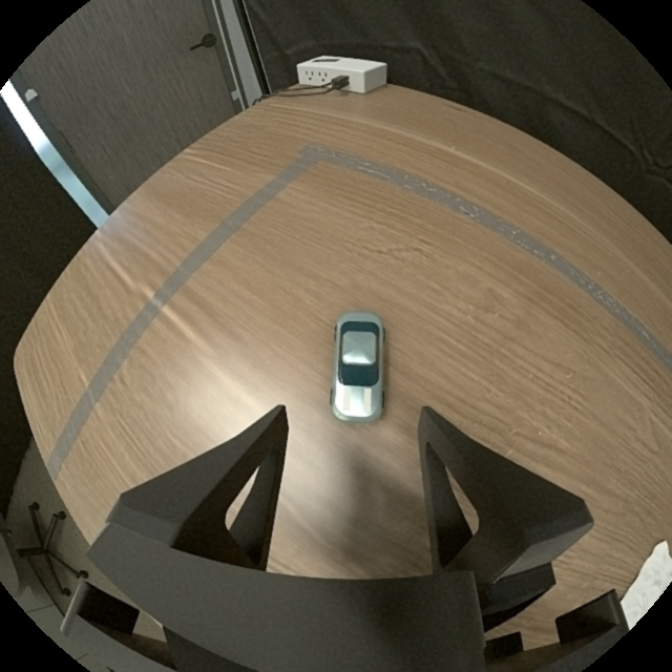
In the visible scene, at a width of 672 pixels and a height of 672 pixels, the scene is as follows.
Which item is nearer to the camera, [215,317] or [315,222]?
[215,317]

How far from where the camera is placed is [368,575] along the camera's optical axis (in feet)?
0.438

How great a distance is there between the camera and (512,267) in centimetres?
20.7

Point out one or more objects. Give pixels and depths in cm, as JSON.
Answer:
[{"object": "toy car", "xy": [345, 396], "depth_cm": 16.5}, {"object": "white box", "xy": [339, 78], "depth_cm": 31.7}]

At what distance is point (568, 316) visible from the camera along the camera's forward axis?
7.36 inches

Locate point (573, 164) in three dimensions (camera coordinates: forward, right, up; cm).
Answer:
(27.3, 36.3, 26.2)

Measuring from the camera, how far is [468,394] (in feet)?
0.566

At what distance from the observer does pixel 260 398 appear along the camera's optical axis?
0.593ft

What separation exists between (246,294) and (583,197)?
1.374ft

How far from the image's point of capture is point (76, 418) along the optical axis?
180 millimetres

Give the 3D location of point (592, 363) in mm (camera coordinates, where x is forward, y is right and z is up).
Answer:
(170, 213, -23)

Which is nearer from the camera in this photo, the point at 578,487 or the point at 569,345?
the point at 578,487

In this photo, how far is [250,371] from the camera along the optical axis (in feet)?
0.617

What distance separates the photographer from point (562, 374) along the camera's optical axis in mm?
170

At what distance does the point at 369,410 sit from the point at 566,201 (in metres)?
0.339

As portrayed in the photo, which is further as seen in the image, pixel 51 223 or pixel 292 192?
pixel 51 223

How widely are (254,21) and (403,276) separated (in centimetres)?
71.6

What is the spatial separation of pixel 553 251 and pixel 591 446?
17.9cm
